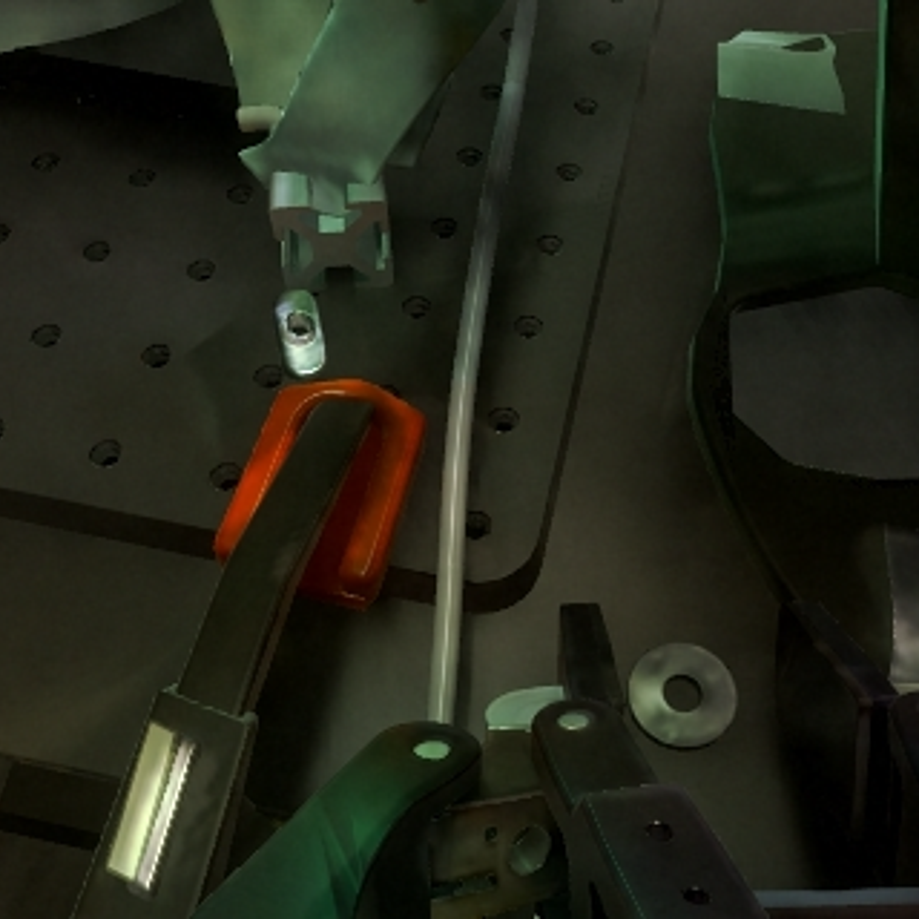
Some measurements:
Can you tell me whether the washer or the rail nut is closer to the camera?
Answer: the washer
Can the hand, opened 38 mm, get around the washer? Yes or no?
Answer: yes
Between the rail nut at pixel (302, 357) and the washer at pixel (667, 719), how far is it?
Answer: 104 mm
